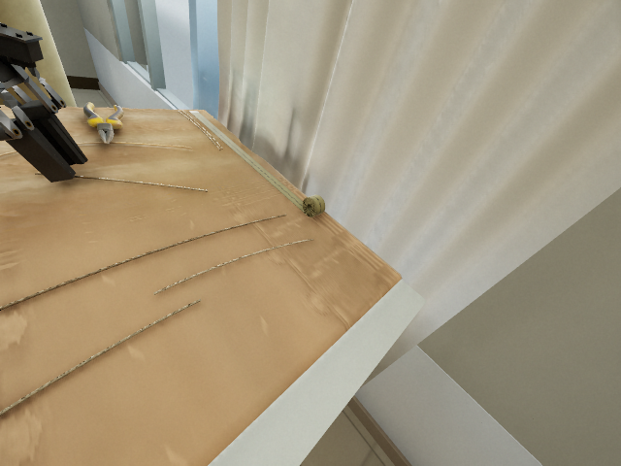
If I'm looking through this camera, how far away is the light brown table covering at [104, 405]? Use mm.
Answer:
Approx. 153mm.
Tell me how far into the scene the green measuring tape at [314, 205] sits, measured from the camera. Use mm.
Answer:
Approx. 342mm.
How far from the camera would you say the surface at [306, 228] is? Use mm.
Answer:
Approx. 340mm.
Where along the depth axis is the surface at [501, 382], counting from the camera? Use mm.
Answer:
Approx. 432mm.
